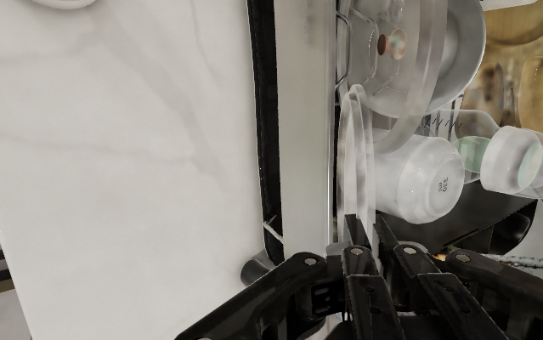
What distance is pixel (10, 295) from the camera at, in centimeters? Leave out the unit. 92.9
What distance is pixel (517, 220) from the camera at, in centimeters? Leave out the unit. 35.7
Pick the nearer of the dish rack at (313, 229) and the clear round dish at (359, 142). clear round dish
